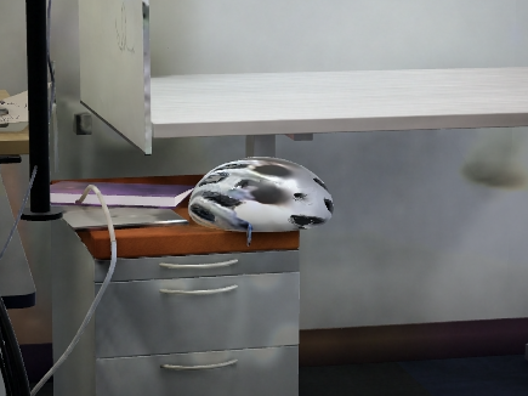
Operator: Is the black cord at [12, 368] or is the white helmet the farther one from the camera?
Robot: white helmet
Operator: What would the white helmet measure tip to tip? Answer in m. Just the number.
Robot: 0.25
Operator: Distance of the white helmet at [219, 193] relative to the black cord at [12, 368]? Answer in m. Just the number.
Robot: 1.24
